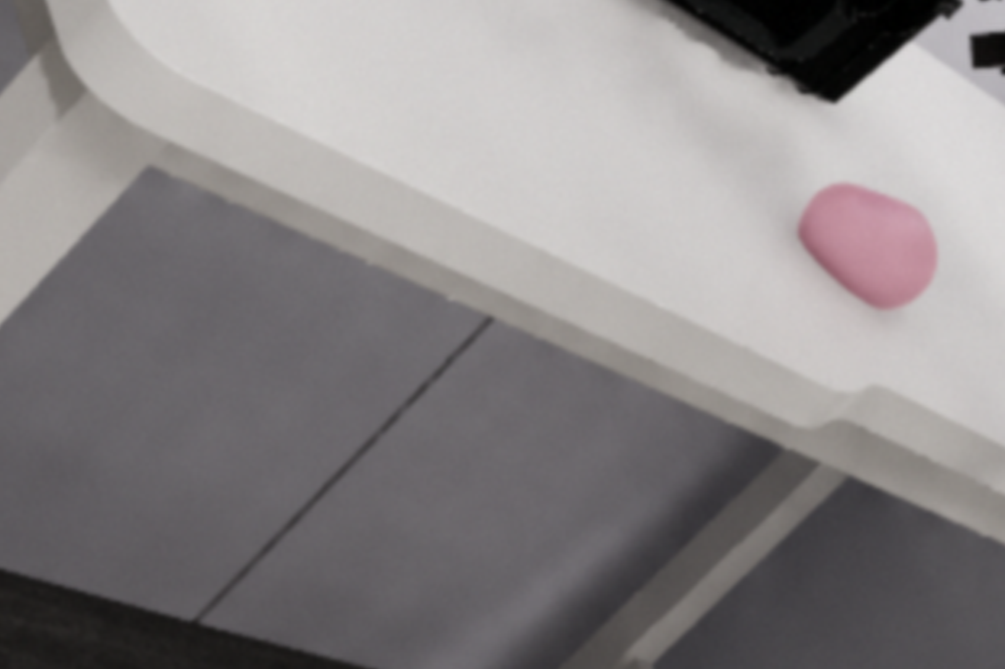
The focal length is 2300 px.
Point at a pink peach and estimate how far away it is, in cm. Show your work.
Position in the image: (893, 253)
Endpoints: (821, 189), (923, 292)
Size in pixels = √((923 - 821)² + (292 - 189)²) = 145 px
Physical size ≈ 7.3 cm
Distance = focal length × physical size / size in pixels = 2300 × 7.3 / 145 = 115.8 cm
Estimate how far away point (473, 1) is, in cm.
104.3
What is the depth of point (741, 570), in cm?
201.1
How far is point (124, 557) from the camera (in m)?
1.781
